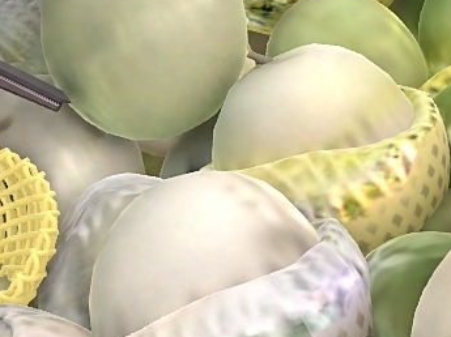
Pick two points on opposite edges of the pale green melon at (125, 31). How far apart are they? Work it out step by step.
Real size ≈ 9.4 cm
Opposite edges: (40, 31), (247, 31)
Apparent size = 247 - 40 = 207 px
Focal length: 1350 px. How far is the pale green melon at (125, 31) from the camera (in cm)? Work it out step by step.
Depth = focal length · real size / apparent size = 1350 · 9.4 / 207 = 61.3 cm
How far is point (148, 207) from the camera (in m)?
0.514
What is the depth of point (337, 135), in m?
0.565
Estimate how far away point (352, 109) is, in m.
0.571
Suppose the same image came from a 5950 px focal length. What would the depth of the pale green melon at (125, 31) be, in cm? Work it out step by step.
Depth = focal length · real size / apparent size = 5950 · 9.4 / 207 = 270.2 cm
